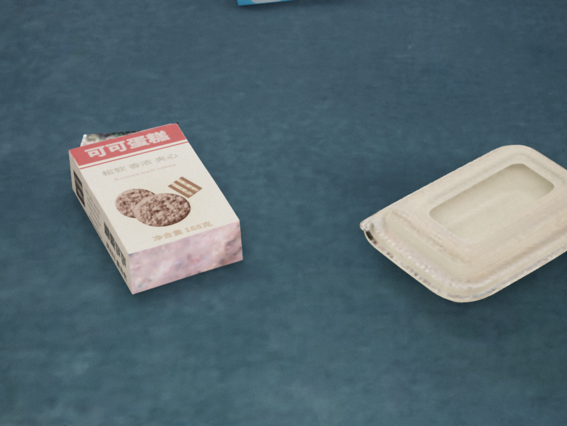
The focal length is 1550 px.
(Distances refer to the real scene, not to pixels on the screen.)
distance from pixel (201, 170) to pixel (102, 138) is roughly 0.1 m
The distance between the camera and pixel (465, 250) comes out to 1.3 m.
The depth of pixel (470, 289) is 1.2 m.
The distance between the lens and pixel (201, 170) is 1.3 m.
